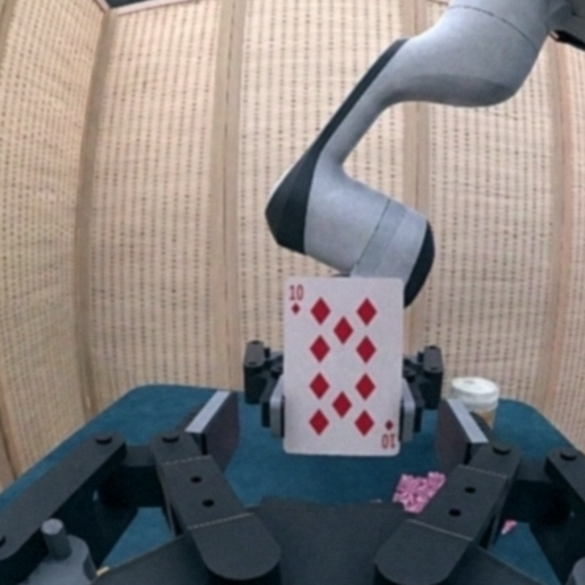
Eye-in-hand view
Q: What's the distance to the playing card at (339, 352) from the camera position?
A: 7.8 in
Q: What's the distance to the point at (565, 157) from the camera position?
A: 41.2 in
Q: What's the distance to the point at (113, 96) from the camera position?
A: 43.3 in
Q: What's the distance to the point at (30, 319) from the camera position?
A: 34.2 in
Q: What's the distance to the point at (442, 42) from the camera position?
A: 13.1 in
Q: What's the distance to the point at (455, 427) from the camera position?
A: 4.6 in
